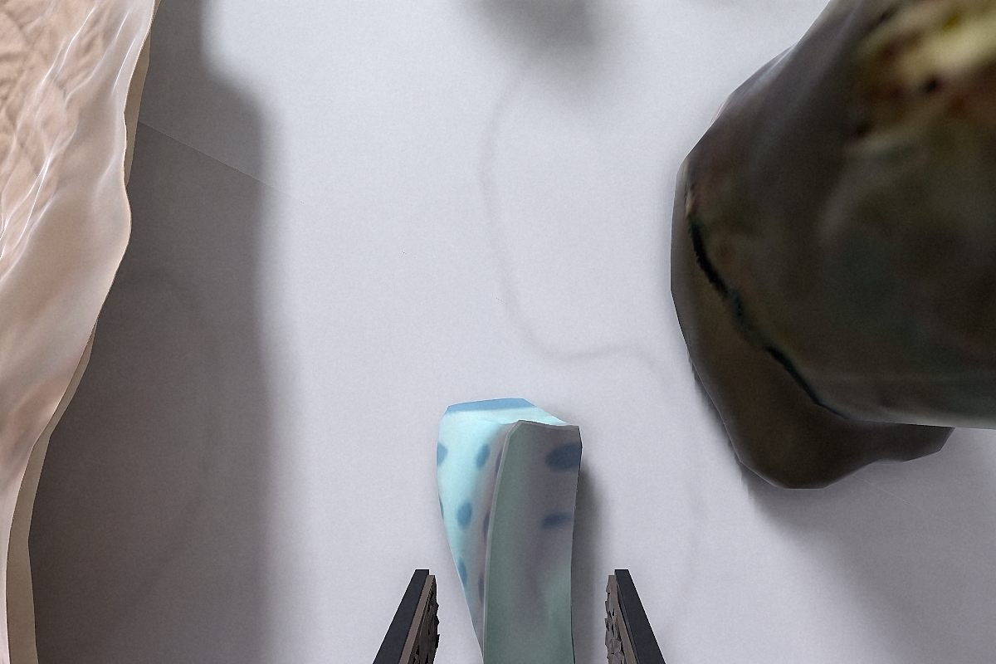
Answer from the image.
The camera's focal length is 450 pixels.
Current distance from fingertips to the point at column 367, row 275 (centimetres)? Leave out the unit.
14
Straight-line distance, gripper fingertips to the point at column 190, row 11 (centimetres)? Leave out the unit.
28
Please say if the point at column 136, row 605 is on the left or right of the tool.
left
